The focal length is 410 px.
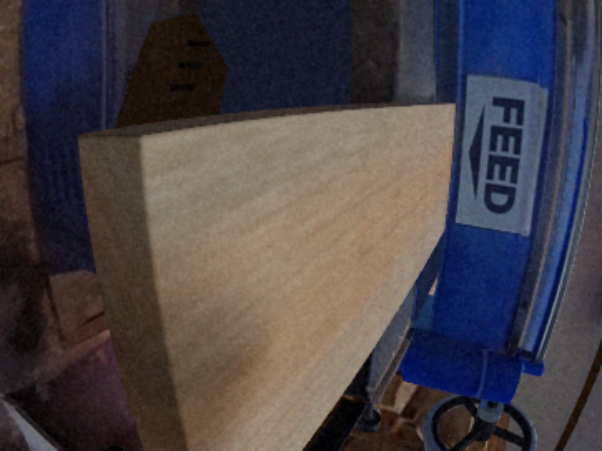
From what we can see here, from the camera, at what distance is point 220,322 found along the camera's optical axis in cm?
10.6

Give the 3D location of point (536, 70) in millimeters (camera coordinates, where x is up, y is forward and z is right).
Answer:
(170, 379, 261)

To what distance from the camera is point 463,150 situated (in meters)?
0.448

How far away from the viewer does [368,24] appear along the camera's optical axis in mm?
318

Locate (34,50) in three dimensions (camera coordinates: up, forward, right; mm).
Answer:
(385, 708, -584)

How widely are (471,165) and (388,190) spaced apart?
0.892ft

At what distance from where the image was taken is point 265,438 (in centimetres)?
14.2

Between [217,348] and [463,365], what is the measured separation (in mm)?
487

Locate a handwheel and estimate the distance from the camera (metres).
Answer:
[481,423], 0.544 metres

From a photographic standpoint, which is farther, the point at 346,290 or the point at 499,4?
the point at 499,4

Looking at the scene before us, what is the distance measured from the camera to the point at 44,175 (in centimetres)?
80.3

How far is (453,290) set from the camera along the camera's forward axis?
0.503m

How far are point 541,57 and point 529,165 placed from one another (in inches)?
4.86

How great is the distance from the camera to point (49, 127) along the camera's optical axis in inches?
29.19

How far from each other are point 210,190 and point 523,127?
42.6 cm

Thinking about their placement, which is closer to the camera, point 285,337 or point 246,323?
point 246,323

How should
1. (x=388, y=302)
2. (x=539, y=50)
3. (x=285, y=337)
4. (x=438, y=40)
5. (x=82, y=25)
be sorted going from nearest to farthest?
1. (x=285, y=337)
2. (x=388, y=302)
3. (x=539, y=50)
4. (x=438, y=40)
5. (x=82, y=25)

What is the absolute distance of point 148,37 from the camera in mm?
705

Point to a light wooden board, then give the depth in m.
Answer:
[243,258], 0.111 m
